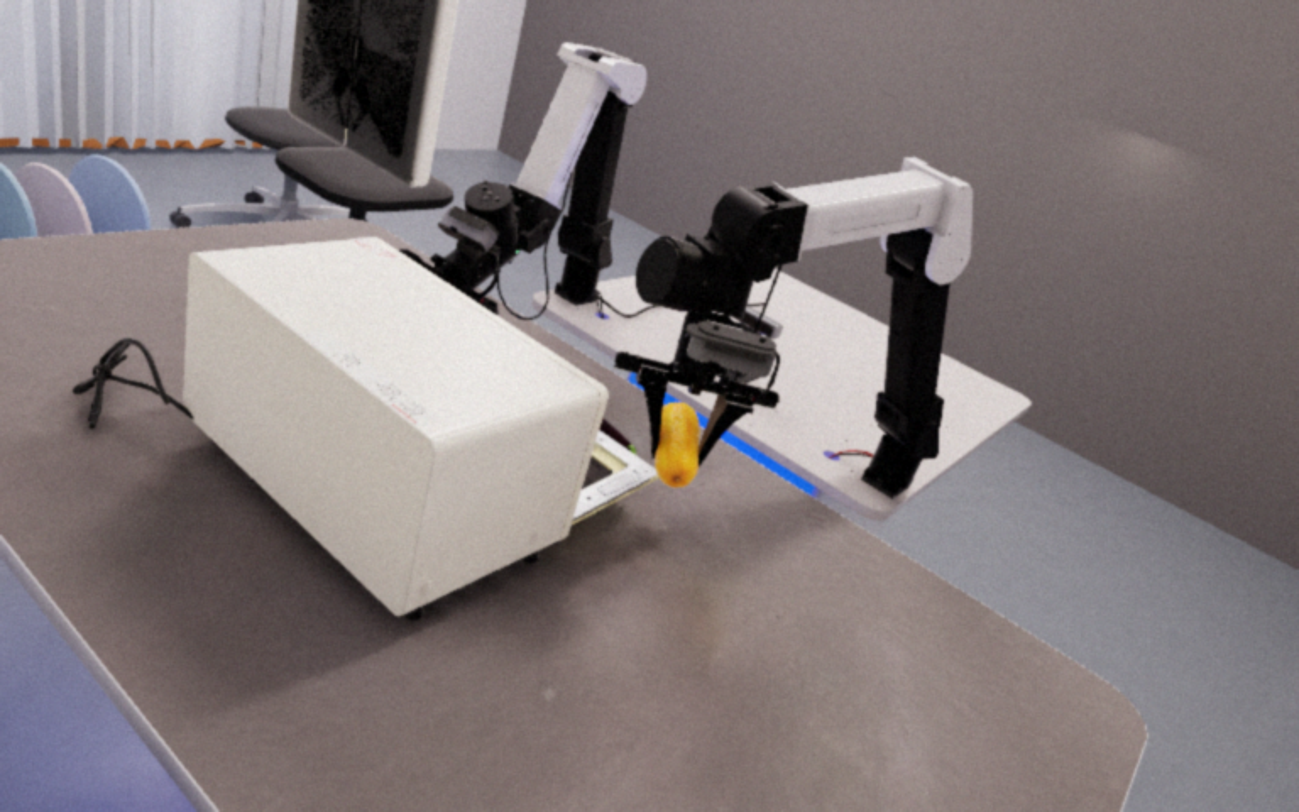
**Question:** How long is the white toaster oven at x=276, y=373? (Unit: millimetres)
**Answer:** approx. 409 millimetres

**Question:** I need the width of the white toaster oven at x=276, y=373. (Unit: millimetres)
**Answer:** approx. 265 millimetres

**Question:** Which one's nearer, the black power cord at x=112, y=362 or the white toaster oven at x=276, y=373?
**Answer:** the white toaster oven

